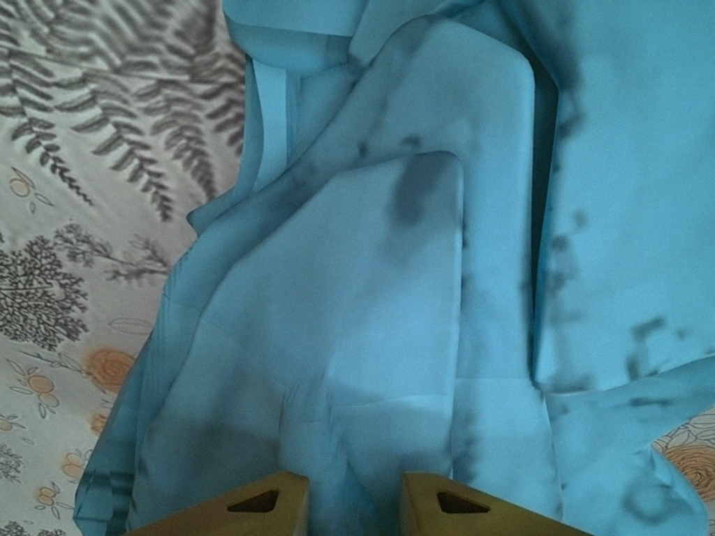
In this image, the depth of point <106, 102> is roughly 18 cm.
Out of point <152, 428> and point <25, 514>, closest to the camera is point <152, 428>.
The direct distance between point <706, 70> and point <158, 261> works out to 19 cm.
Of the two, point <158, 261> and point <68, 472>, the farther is point <68, 472>.
